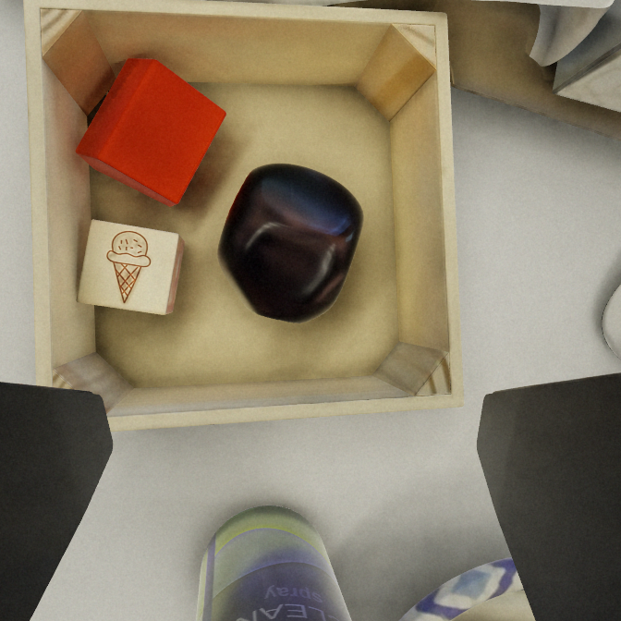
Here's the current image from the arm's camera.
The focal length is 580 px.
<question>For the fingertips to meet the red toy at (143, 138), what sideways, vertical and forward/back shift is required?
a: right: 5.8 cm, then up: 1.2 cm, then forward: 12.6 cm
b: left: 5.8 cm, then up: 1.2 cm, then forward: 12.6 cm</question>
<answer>b</answer>
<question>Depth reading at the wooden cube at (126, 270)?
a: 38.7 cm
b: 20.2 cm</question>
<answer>b</answer>
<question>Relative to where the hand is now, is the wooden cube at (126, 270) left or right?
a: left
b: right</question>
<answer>a</answer>
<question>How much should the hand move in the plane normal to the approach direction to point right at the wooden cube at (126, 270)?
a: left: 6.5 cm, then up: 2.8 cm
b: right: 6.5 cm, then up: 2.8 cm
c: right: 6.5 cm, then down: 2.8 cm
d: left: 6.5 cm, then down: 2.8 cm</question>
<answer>d</answer>
